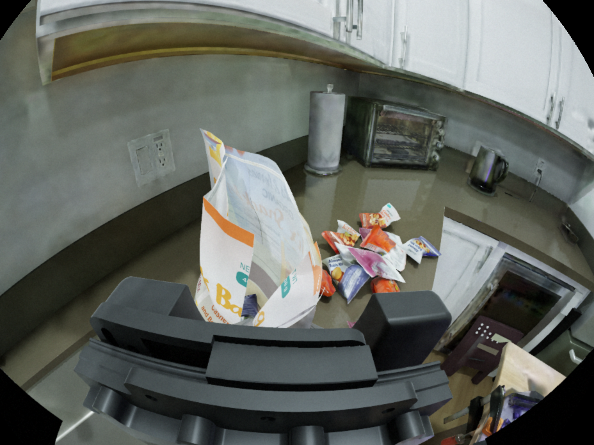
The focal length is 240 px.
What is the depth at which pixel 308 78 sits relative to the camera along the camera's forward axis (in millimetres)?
843

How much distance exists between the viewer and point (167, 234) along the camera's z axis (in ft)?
1.774

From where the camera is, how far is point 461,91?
2.504 feet

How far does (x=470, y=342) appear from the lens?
0.874m

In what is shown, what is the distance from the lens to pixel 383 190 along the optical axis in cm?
80.6

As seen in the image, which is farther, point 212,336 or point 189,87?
point 189,87

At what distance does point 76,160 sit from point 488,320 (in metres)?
1.567

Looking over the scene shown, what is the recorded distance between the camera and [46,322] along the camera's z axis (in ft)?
0.866

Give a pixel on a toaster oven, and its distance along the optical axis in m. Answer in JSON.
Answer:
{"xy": [377, 142], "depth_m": 0.919}

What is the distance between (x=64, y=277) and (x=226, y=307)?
486 mm

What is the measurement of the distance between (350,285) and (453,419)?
1.586 feet

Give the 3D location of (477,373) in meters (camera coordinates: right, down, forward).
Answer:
(1.085, 0.881, 0.898)

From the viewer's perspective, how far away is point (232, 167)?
0.827ft

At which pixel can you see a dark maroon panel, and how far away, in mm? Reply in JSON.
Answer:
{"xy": [477, 350], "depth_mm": 856}

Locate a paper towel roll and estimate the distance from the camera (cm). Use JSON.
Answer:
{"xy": [325, 127], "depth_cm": 77.6}

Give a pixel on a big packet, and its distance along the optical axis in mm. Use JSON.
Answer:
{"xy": [232, 265], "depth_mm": 128}

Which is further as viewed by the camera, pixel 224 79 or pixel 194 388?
pixel 224 79

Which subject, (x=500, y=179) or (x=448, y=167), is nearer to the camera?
(x=500, y=179)

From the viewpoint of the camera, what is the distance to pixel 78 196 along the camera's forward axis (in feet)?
1.087

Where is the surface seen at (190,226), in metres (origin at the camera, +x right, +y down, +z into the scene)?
(-0.281, 0.010, 0.579)

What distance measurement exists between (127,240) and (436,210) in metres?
0.927
